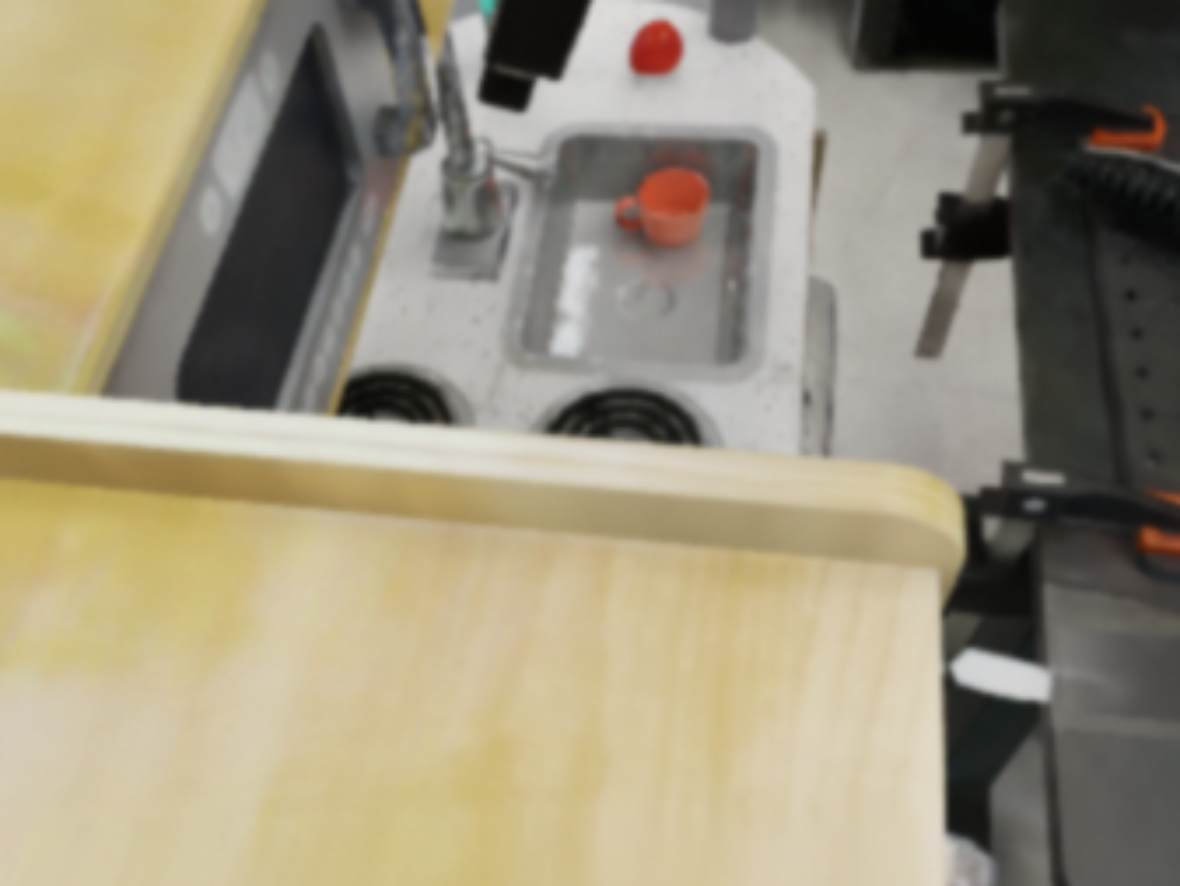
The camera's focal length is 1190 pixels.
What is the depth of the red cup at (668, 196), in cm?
97.4
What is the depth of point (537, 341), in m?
0.901
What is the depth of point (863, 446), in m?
1.418
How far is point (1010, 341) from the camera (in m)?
1.472
